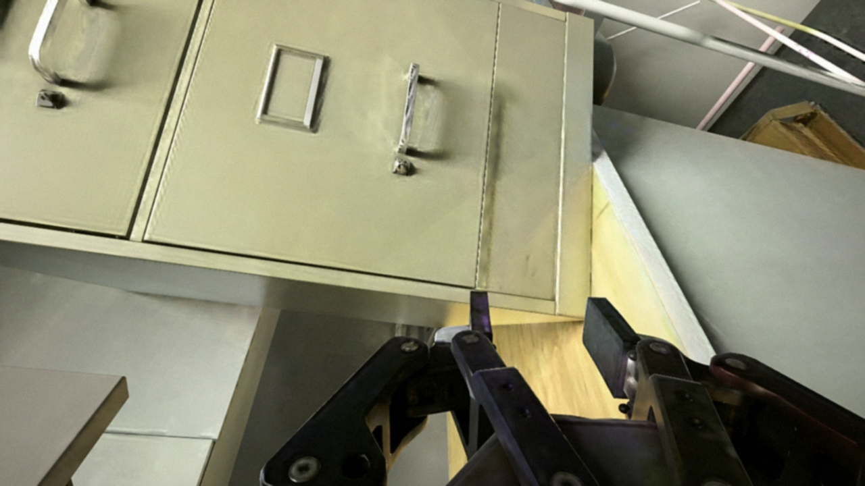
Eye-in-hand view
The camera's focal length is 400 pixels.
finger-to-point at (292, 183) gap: 29 cm.
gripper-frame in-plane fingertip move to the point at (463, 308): Left: 3 cm / down: 12 cm.
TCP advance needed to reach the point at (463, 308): 25 cm.
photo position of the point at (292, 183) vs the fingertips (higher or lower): Higher.
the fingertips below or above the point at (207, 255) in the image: Below.
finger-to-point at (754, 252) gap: 44 cm.
